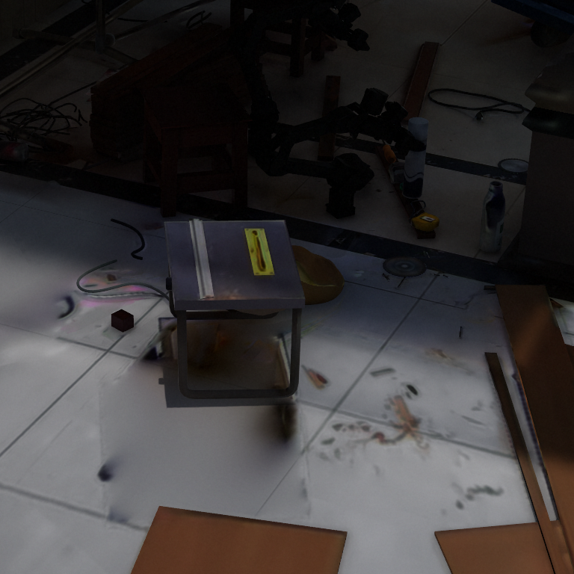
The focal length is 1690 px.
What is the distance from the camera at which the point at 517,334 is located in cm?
423.6

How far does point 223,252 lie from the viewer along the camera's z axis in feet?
13.268

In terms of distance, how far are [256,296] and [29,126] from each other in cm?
164.0

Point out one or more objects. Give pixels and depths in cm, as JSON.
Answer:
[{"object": "black power cord", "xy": [479, 116], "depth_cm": 548.4}]

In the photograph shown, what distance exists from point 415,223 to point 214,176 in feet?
1.919

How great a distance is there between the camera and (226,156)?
4961 millimetres

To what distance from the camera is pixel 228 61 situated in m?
5.404

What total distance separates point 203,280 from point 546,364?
0.876 m

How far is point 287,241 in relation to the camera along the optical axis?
411.0 cm

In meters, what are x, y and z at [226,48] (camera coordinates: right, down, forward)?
(-0.195, -0.774, 5.473)

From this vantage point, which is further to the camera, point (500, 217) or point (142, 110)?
point (142, 110)

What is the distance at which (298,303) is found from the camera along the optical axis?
3.869 metres

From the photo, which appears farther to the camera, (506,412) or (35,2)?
(35,2)

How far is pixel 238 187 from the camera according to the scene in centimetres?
483.2

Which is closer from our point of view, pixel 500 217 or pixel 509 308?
pixel 509 308

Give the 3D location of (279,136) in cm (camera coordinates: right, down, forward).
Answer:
(-2.0, -41.6, 466.3)

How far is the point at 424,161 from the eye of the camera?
15.953 ft

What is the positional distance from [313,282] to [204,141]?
2.072 feet
